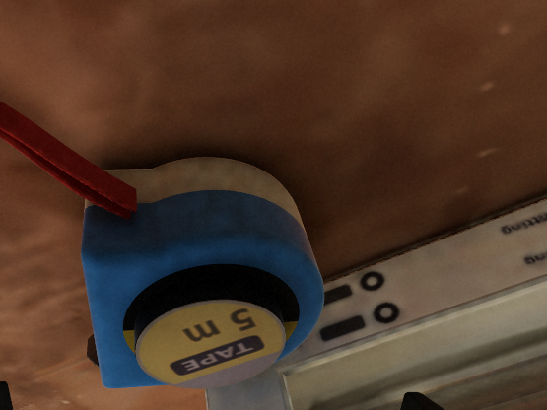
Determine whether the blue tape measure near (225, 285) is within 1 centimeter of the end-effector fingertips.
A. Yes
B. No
B.
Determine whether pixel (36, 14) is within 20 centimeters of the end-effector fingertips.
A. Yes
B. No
A.
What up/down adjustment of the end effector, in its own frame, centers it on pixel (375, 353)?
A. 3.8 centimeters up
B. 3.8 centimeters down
B.
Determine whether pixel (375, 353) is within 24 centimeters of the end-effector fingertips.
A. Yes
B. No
A.
